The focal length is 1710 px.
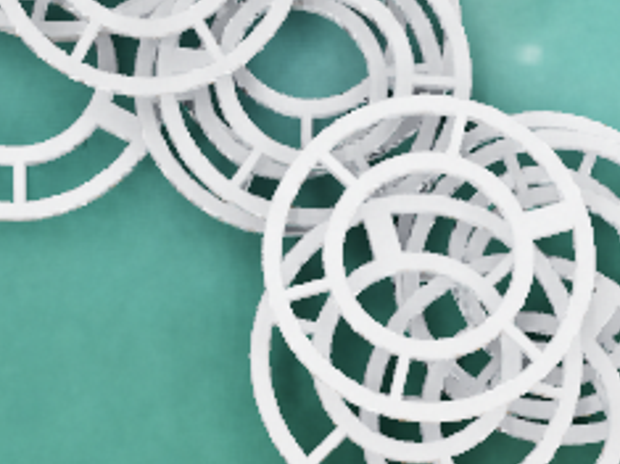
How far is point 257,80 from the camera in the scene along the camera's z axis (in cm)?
29.4

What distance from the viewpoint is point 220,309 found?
0.290m

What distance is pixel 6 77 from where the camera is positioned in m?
0.298

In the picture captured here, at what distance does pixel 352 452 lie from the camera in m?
0.286

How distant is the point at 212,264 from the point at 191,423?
0.088 feet

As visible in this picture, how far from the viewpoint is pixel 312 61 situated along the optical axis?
0.982 ft

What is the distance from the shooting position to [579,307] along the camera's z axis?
26.8cm

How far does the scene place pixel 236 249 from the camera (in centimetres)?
29.2

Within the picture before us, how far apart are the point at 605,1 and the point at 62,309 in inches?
4.31

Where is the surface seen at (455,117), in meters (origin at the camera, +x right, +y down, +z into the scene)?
(0.024, -0.019, 0.283)

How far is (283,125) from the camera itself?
0.297 m

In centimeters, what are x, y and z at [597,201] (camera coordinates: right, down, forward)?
(4.8, -0.5, 28.5)

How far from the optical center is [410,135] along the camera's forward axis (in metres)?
0.293

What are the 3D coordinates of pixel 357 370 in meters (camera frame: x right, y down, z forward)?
(0.008, 0.023, 0.288)
